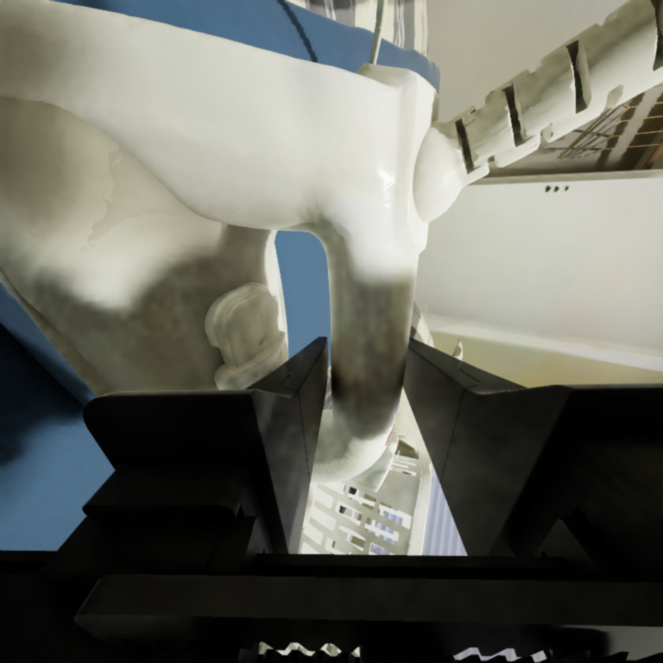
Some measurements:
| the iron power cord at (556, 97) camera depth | 3.6 centimeters |
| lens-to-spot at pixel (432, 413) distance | 7.4 centimeters |
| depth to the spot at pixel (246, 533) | 3.6 centimeters |
